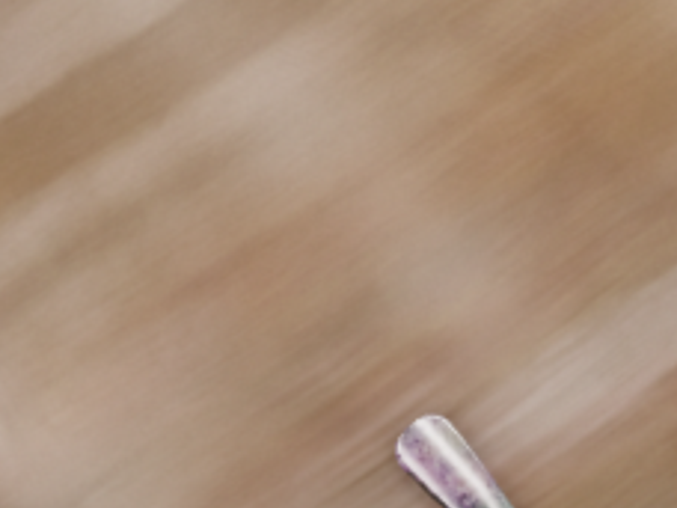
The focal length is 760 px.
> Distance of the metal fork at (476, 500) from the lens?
0.229 m
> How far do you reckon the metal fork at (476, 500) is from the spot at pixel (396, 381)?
0.044 m
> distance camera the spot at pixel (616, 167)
0.246 m
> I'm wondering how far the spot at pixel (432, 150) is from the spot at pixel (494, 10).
0.050 m
